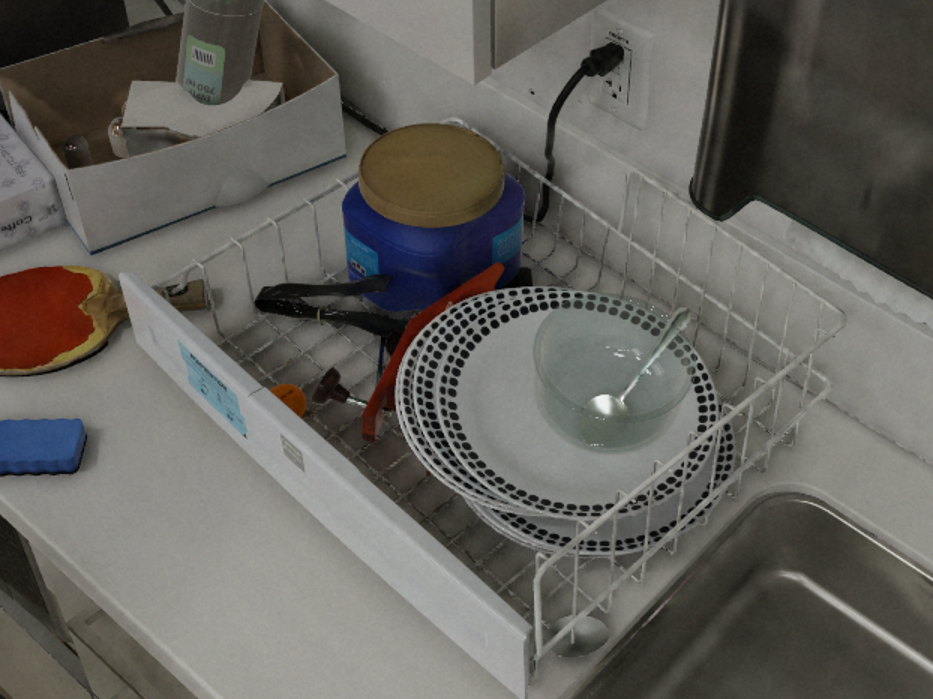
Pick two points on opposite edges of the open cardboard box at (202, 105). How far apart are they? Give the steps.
True size ~ 33.0 cm
Endpoints: (42, 163), (326, 62)
Size in pixels = sqrt((326 - 42)**2 + (163 - 62)**2) = 301 px
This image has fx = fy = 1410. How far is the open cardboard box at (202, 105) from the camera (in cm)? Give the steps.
Depth = focal length * true size / size in pixels = 1410 * 33.0 / 301 = 154.6 cm
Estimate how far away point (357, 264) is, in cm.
148.4
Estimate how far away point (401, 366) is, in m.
1.35
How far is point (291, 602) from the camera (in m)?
1.25
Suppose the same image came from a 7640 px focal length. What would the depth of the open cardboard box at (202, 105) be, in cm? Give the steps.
Depth = focal length * true size / size in pixels = 7640 * 33.0 / 301 = 837.6 cm
